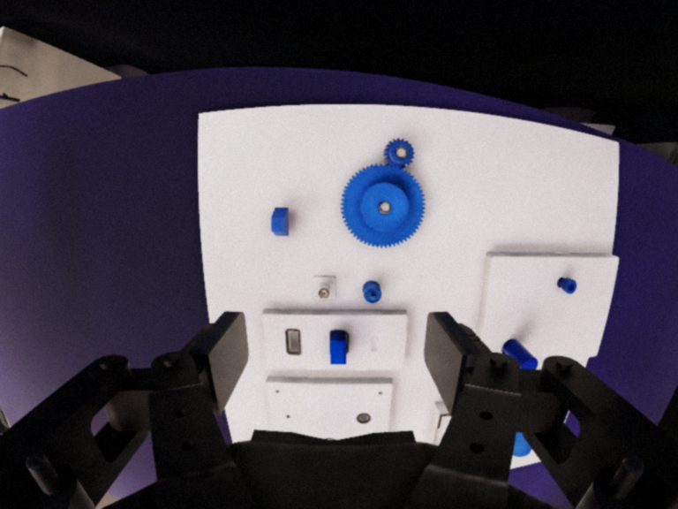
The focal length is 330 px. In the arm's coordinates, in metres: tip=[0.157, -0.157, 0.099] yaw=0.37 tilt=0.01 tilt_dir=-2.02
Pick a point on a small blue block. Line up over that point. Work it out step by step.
Small blue block: pixel (276, 229)
Going straight down, the gripper lands at: (339, 259)
Offset right in the image ≈ -0.042 m
Offset up in the image ≈ 0.027 m
Image right, in the arm's axes = (cos(yaw), sin(yaw)) = (cos(0.37), sin(0.37)) = (0.932, 0.362)
Image up, in the arm's axes = (-sin(yaw), cos(yaw)) = (-0.362, 0.932)
Move = offset right × image right + offset up × image up = -0.042 × (0.932, 0.362) + 0.027 × (-0.362, 0.932) = (-0.049, 0.010) m
Goal = tip + move = (0.157, -0.157) + (-0.049, 0.010) = (0.108, -0.147) m
Length of the move = √((-0.049)² + 0.010²) = 0.050 m
Already lined up (within 0.02 m)? 0.050 ≥ 0.02, so no
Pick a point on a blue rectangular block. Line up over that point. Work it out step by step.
Blue rectangular block: pixel (340, 350)
Going straight down, the gripper lands at: (339, 259)
Offset right in the image ≈ 0.001 m
Offset up in the image ≈ -0.064 m
Image right, in the arm's axes = (cos(yaw), sin(yaw)) = (cos(0.37), sin(0.37)) = (0.932, 0.362)
Image up, in the arm's axes = (-sin(yaw), cos(yaw)) = (-0.362, 0.932)
Move = offset right × image right + offset up × image up = 0.001 × (0.932, 0.362) + (-0.064) × (-0.362, 0.932) = (0.024, -0.059) m
Goal = tip + move = (0.157, -0.157) + (0.024, -0.059) = (0.181, -0.216) m
Length of the move = √(0.024² + (-0.059)²) = 0.064 m
Already lined up (within 0.02 m)? 0.064 ≥ 0.02, so no
